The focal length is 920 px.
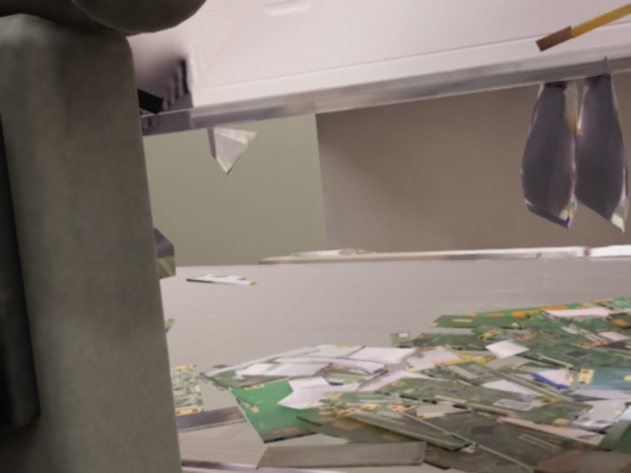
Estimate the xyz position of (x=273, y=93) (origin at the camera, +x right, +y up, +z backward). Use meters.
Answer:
(-0.062, 0.212, -1.367)

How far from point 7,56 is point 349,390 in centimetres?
38.3

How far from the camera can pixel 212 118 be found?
1440mm

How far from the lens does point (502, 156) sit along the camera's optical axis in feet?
5.754

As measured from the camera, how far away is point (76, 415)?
1.572 feet

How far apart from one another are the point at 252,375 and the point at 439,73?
612 millimetres

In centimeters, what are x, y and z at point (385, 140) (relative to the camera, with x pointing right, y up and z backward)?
(14.2, 19.3, -185.8)

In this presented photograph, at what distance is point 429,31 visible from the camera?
1241 millimetres

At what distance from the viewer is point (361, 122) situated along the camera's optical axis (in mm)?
1877

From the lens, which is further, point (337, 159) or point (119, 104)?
point (337, 159)

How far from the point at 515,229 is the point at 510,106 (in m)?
0.232

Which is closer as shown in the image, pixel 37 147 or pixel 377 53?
pixel 37 147

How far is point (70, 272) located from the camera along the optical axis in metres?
0.473

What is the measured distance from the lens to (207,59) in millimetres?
1414

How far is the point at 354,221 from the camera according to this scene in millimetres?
1916

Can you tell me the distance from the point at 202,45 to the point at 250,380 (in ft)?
2.502

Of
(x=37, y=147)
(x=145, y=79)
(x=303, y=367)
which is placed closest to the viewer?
(x=37, y=147)
